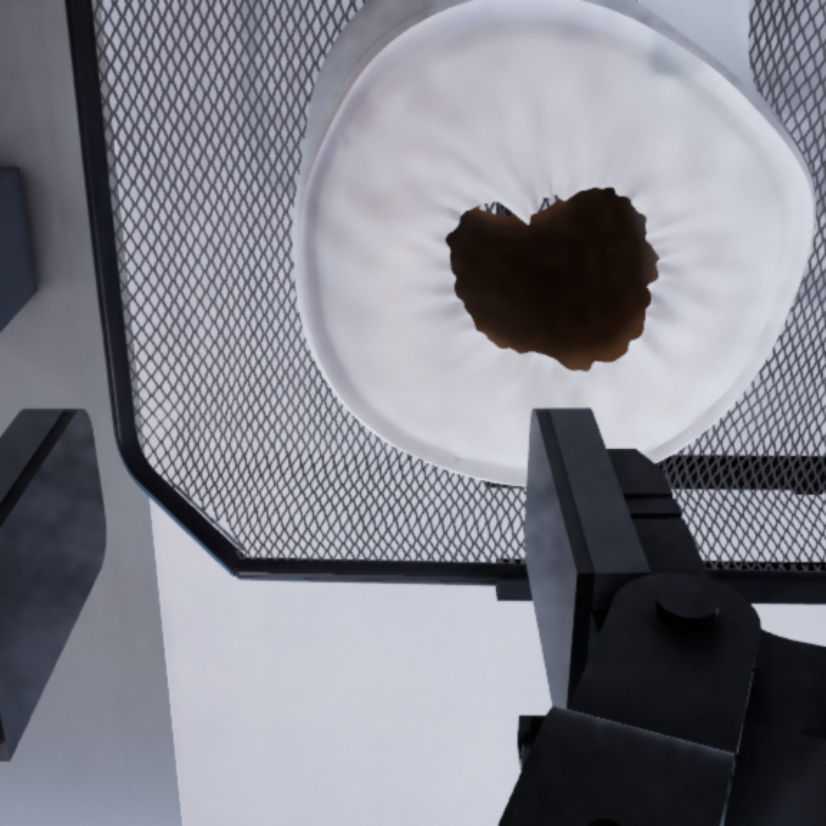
Q1. Vertically, in the gripper's view, how far is the file tray rack located at (787, 592) from the jaws' center line?
A1. 0.117 meters down in the wrist view.

Q2. What is the depth value of the file tray rack located at (787, 592)?
A2. Around 0.313 meters.

Q3. Project the fingertip-to-black mesh file tray located at (128, 438) vector onto the approach axis: how long is it?
A3. About 0.179 meters along the axis.

Q4. The file tray rack located at (787, 592) — left of the gripper or not?
A4. no

